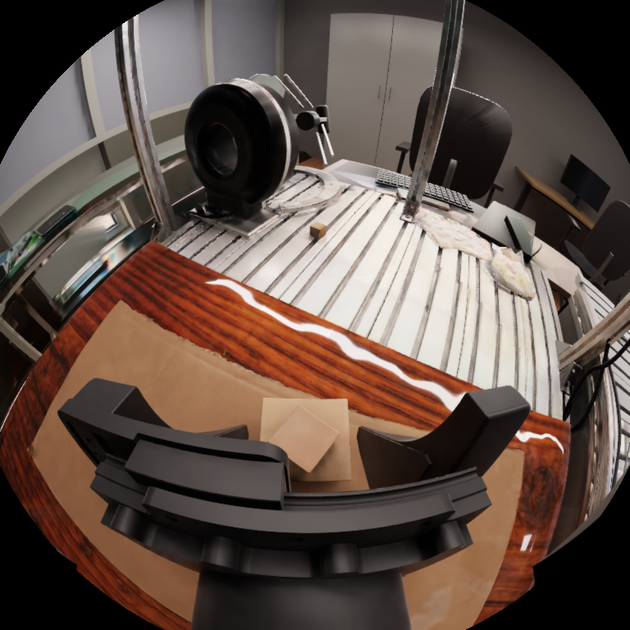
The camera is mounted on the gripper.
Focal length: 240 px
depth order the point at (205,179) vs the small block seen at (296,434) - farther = point at (205,179)
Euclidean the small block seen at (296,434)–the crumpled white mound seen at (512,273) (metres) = 0.461
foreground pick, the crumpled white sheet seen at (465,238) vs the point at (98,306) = point at (98,306)
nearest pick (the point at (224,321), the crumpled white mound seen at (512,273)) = point at (224,321)
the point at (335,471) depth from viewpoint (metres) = 0.132
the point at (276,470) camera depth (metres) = 0.033
